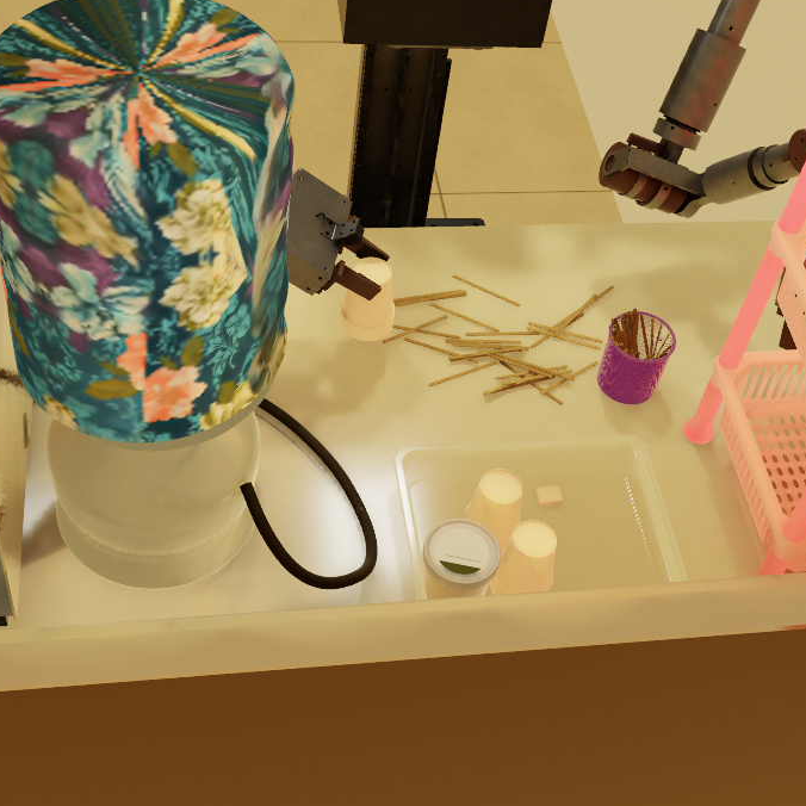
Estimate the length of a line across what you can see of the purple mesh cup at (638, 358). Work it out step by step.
Real size ≈ 8.3 cm
Opposite edges: (604, 349), (665, 366)
Apparent size = √((665 − 604)² + (366 − 349)²) = 63 px
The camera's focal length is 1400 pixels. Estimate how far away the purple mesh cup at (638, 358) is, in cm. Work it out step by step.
Depth = focal length × real size ÷ apparent size = 1400 × 8.3 ÷ 63 = 184.4 cm
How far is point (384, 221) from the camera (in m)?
2.573
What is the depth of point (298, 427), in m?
1.784
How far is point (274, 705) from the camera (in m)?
1.692
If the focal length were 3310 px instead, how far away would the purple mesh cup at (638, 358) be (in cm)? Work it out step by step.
Depth = focal length × real size ÷ apparent size = 3310 × 8.3 ÷ 63 = 436.1 cm
